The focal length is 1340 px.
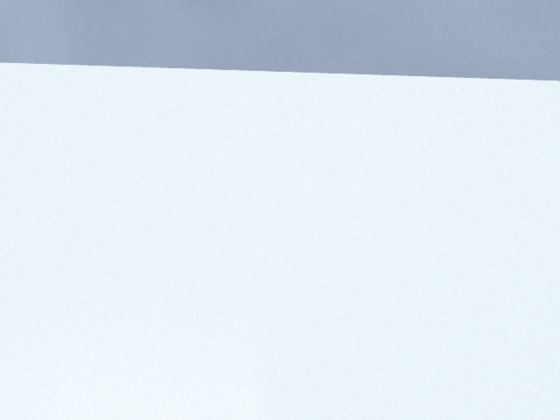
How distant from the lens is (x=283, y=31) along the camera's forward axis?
152.1 centimetres

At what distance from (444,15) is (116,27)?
39.5 cm

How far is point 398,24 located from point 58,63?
1.419ft

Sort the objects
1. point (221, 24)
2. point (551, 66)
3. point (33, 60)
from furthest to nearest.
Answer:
point (33, 60), point (221, 24), point (551, 66)

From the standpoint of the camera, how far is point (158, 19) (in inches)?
61.62

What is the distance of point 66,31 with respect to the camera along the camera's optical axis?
1611 millimetres

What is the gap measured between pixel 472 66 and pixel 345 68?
0.146 metres

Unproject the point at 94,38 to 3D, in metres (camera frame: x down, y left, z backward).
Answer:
(-0.206, 0.221, -1.603)

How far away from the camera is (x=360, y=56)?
1.503 m

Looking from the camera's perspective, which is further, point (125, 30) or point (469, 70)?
point (125, 30)

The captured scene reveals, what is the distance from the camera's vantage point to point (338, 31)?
59.03 inches

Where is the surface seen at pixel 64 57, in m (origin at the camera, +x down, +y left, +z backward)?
(-0.185, 0.262, -1.627)

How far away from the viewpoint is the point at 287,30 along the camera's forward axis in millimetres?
1518

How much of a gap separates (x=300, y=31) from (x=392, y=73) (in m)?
0.115

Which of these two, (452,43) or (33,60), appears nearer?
(452,43)

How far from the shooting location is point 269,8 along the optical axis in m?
1.515

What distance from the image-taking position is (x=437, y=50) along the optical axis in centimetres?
147.1

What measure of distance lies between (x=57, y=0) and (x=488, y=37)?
0.518 meters

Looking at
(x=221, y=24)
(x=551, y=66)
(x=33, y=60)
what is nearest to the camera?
(x=551, y=66)

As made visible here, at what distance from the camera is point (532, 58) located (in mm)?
1440

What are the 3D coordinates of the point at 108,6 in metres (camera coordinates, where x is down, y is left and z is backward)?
(-0.240, 0.203, -1.580)

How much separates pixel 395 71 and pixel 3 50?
0.496m

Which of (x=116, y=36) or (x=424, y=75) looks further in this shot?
(x=116, y=36)
